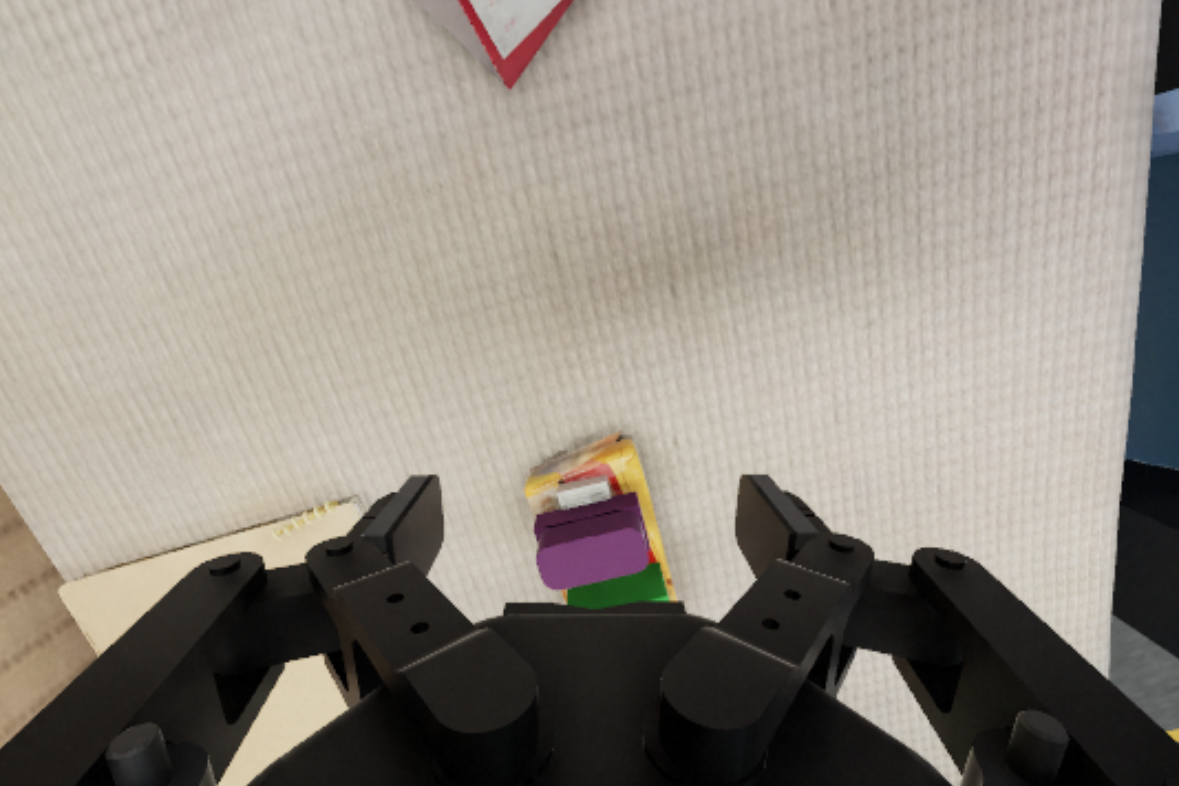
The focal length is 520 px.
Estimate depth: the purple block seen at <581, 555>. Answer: 28.0 cm
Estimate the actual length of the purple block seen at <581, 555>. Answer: 6.5 cm
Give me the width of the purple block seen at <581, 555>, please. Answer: 4.4 cm
